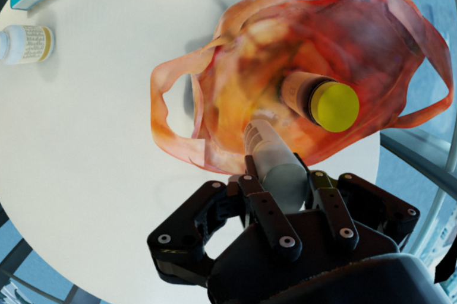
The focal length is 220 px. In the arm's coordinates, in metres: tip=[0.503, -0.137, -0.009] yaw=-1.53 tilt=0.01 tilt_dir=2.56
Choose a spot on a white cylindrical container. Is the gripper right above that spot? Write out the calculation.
White cylindrical container: at (255, 130)
Going straight down, the gripper lands at: (260, 138)
Gap right in the picture ≈ -0.010 m
Gap up in the picture ≈ 0.021 m
Picture right, in the arm's axes = (cos(yaw), sin(yaw)) = (cos(-1.53), sin(-1.53)) = (0.041, -0.999)
Picture up, in the arm's axes = (-sin(yaw), cos(yaw)) = (0.999, 0.041)
Move = gap right × picture right + gap up × picture up = -0.010 × (0.041, -0.999) + 0.021 × (0.999, 0.041) = (0.021, 0.011) m
Goal = tip + move = (0.503, -0.137) + (0.021, 0.011) = (0.524, -0.126) m
Distance to move = √(0.021² + 0.011²) = 0.024 m
Lined up (within 0.02 m)? 0.024 ≥ 0.02, so no
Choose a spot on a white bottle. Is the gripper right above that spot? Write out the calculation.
White bottle: at (25, 43)
Going straight down, the gripper lands at: (260, 138)
Gap right in the picture ≈ -0.290 m
Gap up in the picture ≈ 0.140 m
Picture right, in the arm's axes = (cos(yaw), sin(yaw)) = (cos(-1.53), sin(-1.53)) = (0.041, -0.999)
Picture up, in the arm's axes = (-sin(yaw), cos(yaw)) = (0.999, 0.041)
Move = gap right × picture right + gap up × picture up = -0.290 × (0.041, -0.999) + 0.140 × (0.999, 0.041) = (0.128, 0.295) m
Goal = tip + move = (0.503, -0.137) + (0.128, 0.295) = (0.631, 0.158) m
Distance to move = √(0.128² + 0.295²) = 0.322 m
Lined up (within 0.02 m)? 0.322 ≥ 0.02, so no
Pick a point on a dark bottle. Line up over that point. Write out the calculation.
Dark bottle: at (296, 92)
Going straight down, the gripper lands at: (260, 138)
Gap right in the picture ≈ 0.031 m
Gap up in the picture ≈ 0.053 m
Picture right, in the arm's axes = (cos(yaw), sin(yaw)) = (cos(-1.53), sin(-1.53)) = (0.041, -0.999)
Picture up, in the arm's axes = (-sin(yaw), cos(yaw)) = (0.999, 0.041)
Move = gap right × picture right + gap up × picture up = 0.031 × (0.041, -0.999) + 0.053 × (0.999, 0.041) = (0.054, -0.029) m
Goal = tip + move = (0.503, -0.137) + (0.054, -0.029) = (0.557, -0.166) m
Distance to move = √(0.054² + (-0.029)²) = 0.061 m
Lined up before the move (within 0.02 m)? 0.061 ≥ 0.02, so no
